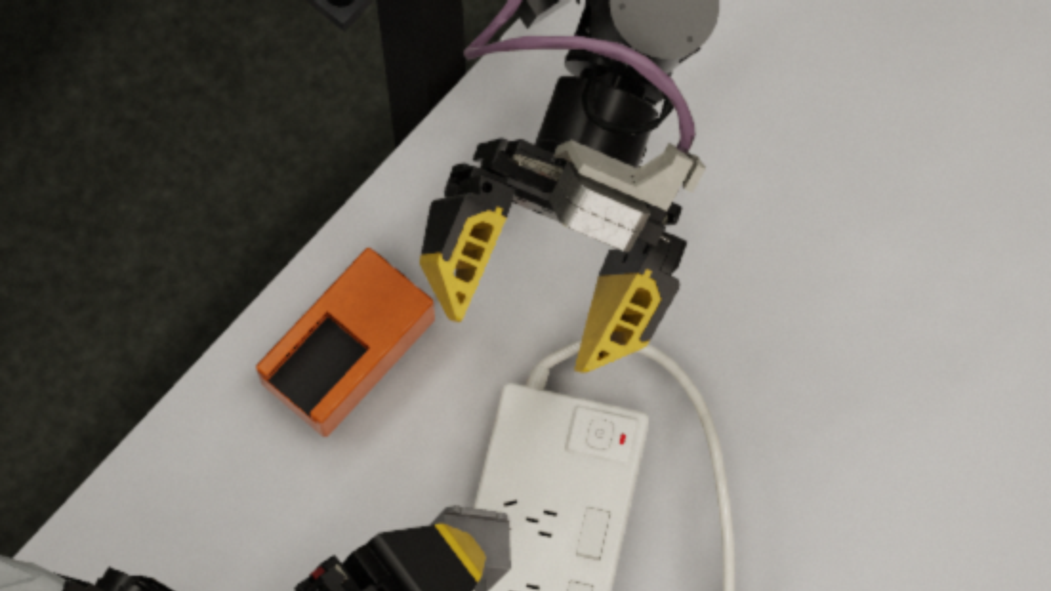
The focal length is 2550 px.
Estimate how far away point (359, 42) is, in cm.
222.0
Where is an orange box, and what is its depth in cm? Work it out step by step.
Pixel: (369, 336)
Opposite edges: (287, 406), (406, 278)
Size in the image = sqrt((406 - 287)^2 + (406 - 278)^2) = 175 px
Actual size: about 10.0 cm
Depth = focal length * actual size / size in the image = 2550 * 10.0 / 175 = 145.7 cm
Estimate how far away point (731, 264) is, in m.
1.52
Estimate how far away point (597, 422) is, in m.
1.47
